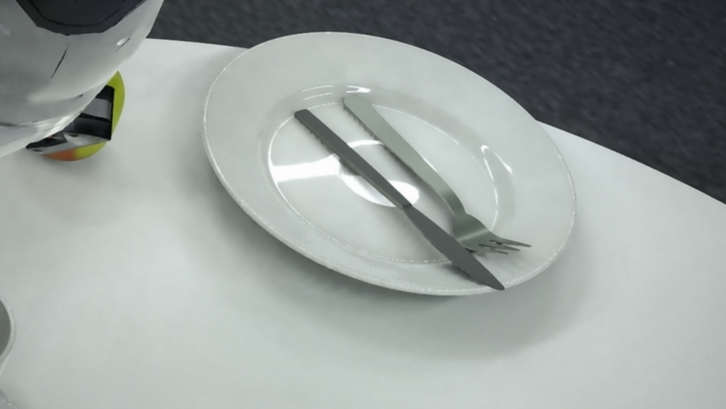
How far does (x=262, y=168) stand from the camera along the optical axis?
1.50 meters

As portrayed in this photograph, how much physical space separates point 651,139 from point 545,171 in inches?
56.06

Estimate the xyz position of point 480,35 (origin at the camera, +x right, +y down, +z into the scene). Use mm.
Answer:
(153, -219, 3031)

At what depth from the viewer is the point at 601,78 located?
3.03m

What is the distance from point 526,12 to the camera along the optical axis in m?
3.10

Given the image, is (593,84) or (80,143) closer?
(80,143)

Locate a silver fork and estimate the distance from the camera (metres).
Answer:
(468, 225), 1.512 metres

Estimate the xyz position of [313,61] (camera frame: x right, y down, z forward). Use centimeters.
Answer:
(-3.4, -9.7, 158.4)

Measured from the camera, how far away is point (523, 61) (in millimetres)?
3013

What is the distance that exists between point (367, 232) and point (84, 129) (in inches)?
16.25

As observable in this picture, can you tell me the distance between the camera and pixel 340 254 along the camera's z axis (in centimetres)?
144.2

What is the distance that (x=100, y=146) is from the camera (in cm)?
146.2

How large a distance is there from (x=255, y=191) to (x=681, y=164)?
61.05 inches

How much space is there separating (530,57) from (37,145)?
6.358 feet

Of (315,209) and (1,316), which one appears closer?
(1,316)

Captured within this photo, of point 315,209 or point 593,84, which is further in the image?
point 593,84

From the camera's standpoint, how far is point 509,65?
299.8cm

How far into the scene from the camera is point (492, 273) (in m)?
1.47

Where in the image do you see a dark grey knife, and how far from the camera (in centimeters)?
(344, 149), 153.0 centimeters
